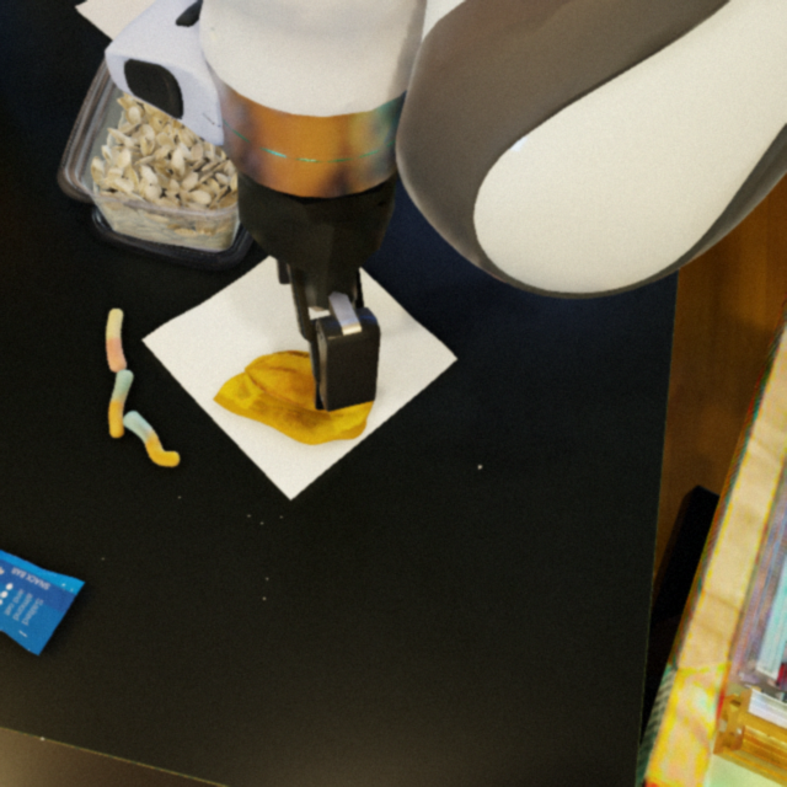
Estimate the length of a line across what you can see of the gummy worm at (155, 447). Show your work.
True size ≈ 5.0 cm
Edges: (125, 415), (173, 466)
Size in the image = √((173 − 125)² + (466 − 415)²) = 70 px
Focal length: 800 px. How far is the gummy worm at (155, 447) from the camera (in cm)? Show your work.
Depth = focal length × true size ÷ size in the image = 800 × 5.0 ÷ 70 = 57.1 cm
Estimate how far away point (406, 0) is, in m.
0.264
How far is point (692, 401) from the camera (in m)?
1.490
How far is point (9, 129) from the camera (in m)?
0.669
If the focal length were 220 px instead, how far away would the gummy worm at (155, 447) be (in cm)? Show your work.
Depth = focal length × true size ÷ size in the image = 220 × 5.0 ÷ 70 = 15.7 cm
